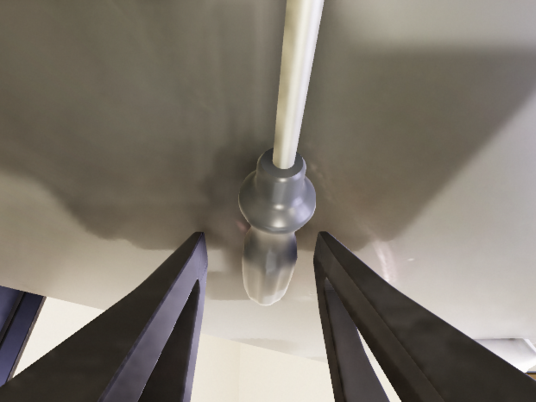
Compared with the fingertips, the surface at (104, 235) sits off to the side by 6 centimetres left.
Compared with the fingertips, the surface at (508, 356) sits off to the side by 24 centimetres right.
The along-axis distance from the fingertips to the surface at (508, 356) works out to 5 centimetres.
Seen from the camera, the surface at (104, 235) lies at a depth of 10 centimetres.
